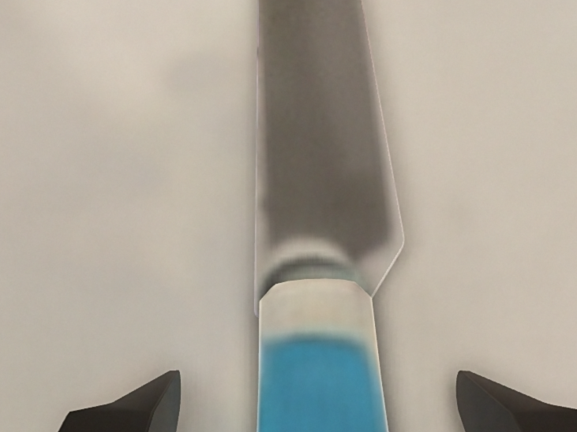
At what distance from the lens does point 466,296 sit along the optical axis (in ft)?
0.591

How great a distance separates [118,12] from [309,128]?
0.060 meters

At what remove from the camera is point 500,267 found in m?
0.183

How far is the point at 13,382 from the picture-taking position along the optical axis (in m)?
0.171

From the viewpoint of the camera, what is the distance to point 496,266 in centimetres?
18.3

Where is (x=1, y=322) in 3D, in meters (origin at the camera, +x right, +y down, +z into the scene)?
(-0.062, 0.023, 0.176)

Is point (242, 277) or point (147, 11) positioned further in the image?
point (147, 11)

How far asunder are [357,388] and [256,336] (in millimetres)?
27

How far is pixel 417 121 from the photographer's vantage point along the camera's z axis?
0.198m

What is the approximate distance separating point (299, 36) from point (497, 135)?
5.4cm

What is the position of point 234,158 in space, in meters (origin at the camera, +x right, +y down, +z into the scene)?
(-0.013, -0.014, 0.193)

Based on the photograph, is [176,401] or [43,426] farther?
[43,426]

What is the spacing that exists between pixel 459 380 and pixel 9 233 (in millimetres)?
104

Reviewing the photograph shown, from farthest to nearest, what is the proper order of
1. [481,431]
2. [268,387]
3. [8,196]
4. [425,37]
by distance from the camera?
[425,37], [8,196], [268,387], [481,431]

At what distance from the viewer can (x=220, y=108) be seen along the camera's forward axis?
0.653 feet

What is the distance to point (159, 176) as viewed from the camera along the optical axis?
191 millimetres

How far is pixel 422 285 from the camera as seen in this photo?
0.181 metres
